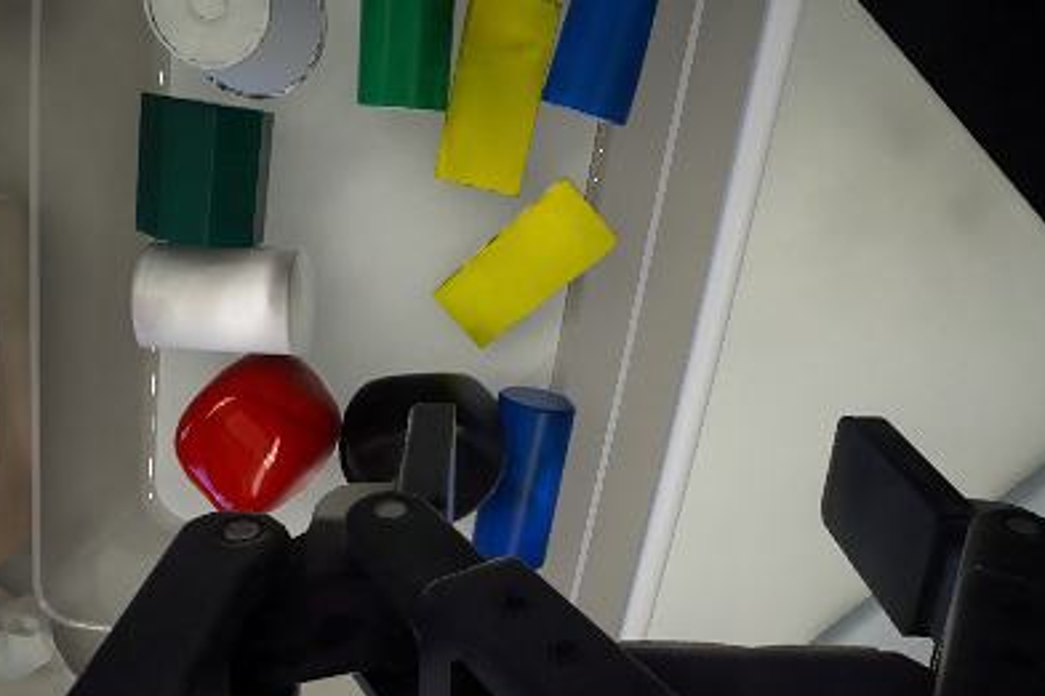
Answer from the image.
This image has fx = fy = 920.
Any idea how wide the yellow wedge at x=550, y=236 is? 1 inch.
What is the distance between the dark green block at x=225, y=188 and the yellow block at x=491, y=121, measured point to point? 3 inches.
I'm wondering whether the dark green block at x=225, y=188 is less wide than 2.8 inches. Yes.
